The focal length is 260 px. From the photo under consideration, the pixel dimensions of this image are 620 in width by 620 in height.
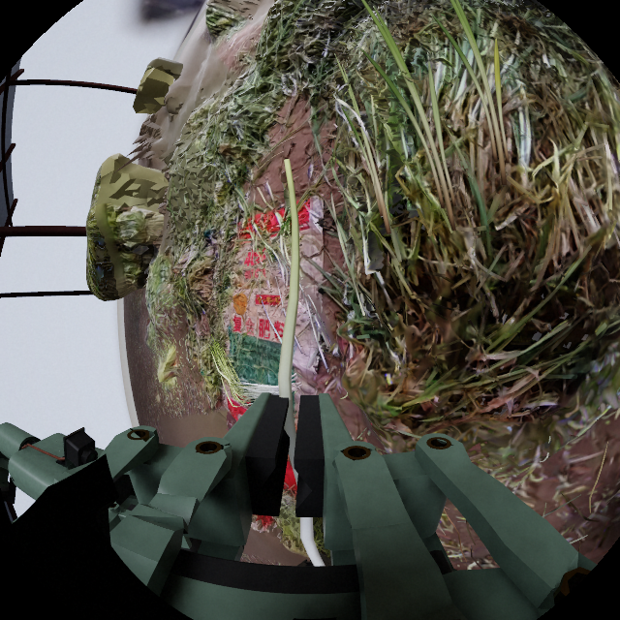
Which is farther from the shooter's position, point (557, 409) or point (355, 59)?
point (355, 59)

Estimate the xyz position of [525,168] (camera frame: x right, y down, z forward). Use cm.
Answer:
(22.5, -14.8, 18.3)

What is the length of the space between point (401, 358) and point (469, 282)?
0.166 m

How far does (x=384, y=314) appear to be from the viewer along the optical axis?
389mm

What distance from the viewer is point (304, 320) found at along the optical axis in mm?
704

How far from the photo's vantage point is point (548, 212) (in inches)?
7.15

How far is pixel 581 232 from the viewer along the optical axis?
16.5 centimetres

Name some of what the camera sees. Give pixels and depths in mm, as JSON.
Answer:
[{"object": "loose pale stalk", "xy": [294, 284], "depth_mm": 104}]

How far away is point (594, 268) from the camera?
16.1cm

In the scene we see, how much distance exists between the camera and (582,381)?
0.241 metres

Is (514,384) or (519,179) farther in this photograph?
(514,384)

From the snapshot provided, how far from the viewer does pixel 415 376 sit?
379mm

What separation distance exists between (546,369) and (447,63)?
1.347ft

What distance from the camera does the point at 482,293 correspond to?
26.6 centimetres

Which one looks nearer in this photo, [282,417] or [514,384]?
[282,417]

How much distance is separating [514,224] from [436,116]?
14.4 cm

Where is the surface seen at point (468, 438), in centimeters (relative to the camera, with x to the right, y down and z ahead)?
(25.7, 20.8, 34.0)

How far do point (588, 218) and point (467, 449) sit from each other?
1.273ft
